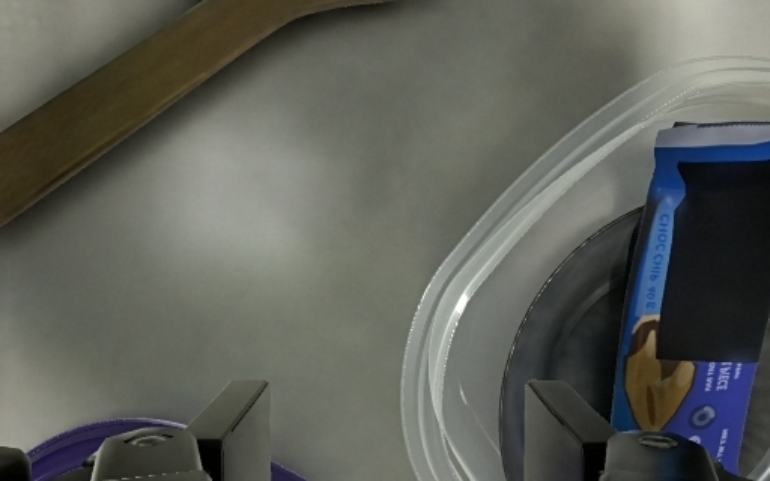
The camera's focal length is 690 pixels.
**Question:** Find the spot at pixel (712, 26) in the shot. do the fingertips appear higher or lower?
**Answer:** Lower.

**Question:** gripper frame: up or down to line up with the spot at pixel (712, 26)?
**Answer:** Up.

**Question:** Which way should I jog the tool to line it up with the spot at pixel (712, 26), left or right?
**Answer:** Right.

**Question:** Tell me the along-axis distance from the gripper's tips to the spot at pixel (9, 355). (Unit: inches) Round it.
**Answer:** 3 in.

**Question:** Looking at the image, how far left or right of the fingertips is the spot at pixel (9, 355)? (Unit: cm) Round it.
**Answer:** 12 cm left.

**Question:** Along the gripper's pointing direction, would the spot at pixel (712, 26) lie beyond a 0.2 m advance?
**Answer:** No.

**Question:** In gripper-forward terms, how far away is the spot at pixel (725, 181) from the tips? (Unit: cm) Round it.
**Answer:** 6 cm.

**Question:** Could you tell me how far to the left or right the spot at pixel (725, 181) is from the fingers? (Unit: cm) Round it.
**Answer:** 9 cm right.

